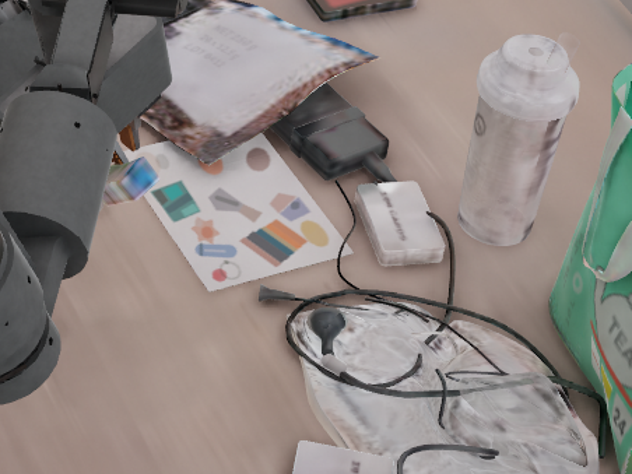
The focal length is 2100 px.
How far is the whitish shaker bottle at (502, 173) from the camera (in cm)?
194.6
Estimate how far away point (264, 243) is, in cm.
199.3
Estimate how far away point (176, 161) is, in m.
2.08
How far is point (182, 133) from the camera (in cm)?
209.7
